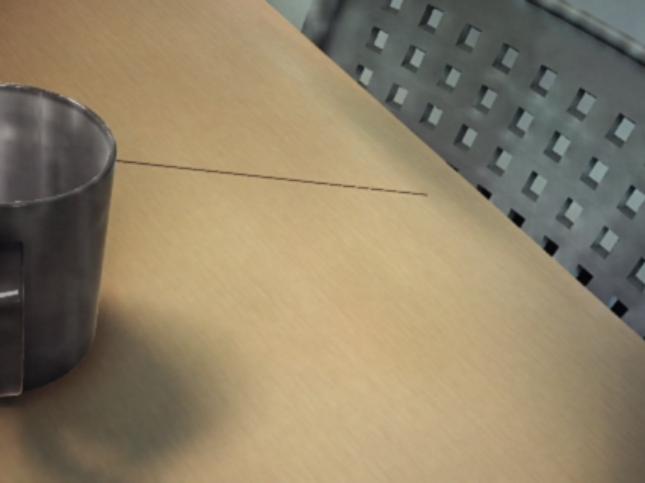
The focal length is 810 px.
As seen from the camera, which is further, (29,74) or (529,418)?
(29,74)

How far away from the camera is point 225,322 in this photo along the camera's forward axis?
1.216ft

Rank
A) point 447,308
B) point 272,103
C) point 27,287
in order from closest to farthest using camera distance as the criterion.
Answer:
point 27,287 → point 447,308 → point 272,103

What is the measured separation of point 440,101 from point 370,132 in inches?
5.56

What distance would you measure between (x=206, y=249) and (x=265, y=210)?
2.00 inches

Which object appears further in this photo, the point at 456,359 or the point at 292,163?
the point at 292,163

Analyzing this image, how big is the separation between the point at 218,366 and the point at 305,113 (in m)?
0.237

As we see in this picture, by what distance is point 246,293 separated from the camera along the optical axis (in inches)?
15.31

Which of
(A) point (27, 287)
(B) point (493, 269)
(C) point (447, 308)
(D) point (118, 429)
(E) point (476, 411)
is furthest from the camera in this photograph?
(B) point (493, 269)

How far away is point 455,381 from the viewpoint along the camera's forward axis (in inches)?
14.83

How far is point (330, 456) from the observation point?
326 millimetres

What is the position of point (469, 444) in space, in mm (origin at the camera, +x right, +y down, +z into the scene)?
(63, 88, 349)

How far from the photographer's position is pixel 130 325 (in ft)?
1.166

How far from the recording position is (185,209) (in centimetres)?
42.8

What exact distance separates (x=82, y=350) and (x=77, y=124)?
0.091 m

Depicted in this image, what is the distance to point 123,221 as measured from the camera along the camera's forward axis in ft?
1.341

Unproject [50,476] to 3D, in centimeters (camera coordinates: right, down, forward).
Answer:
(-9.8, 8.5, 29.0)

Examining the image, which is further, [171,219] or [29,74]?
[29,74]

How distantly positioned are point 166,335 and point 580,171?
0.360 metres

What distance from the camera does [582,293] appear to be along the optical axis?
45.5 centimetres

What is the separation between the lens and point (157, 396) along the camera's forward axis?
1.079ft

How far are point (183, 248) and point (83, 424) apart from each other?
0.117 m

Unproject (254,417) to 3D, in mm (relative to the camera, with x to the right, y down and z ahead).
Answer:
(-28, 73, 332)
